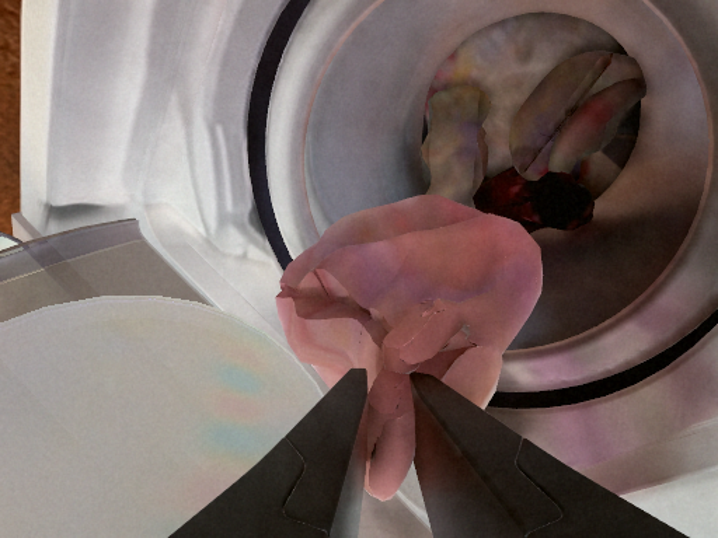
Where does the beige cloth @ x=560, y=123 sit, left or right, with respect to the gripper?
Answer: right
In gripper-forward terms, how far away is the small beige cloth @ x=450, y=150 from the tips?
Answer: about 28.7cm
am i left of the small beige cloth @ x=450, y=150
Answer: yes
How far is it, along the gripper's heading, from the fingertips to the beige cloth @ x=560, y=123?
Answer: about 26.2cm
